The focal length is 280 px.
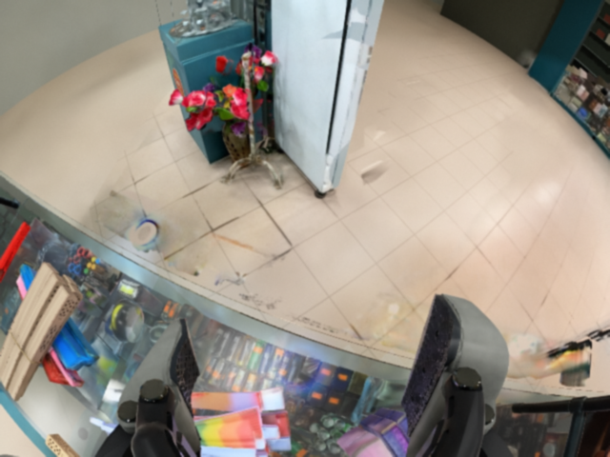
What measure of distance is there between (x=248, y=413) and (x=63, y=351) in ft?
0.859

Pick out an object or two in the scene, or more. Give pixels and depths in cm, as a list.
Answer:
- folded red fan (7, 254): 32.9 cm

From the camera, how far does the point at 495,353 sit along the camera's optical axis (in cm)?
6.0

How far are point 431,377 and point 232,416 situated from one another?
0.243 metres

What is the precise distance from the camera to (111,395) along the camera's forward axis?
0.262 meters

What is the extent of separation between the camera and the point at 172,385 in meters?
0.066

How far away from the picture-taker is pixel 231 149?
59.39 inches

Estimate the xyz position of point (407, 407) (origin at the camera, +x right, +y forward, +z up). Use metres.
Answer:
(0.043, 0.097, -0.075)

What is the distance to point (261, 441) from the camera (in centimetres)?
22.8

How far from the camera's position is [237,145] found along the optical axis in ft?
4.789

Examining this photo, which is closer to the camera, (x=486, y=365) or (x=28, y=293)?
(x=486, y=365)

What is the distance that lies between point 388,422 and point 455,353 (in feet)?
0.819

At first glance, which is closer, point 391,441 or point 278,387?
point 391,441

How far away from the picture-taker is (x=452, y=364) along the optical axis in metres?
0.064

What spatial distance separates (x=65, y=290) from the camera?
0.252 meters

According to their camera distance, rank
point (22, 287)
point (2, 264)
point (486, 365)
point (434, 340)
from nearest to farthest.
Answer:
point (486, 365) → point (434, 340) → point (22, 287) → point (2, 264)

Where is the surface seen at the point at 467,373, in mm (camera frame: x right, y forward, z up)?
(41, 56, -36)

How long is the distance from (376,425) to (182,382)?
26.8 centimetres
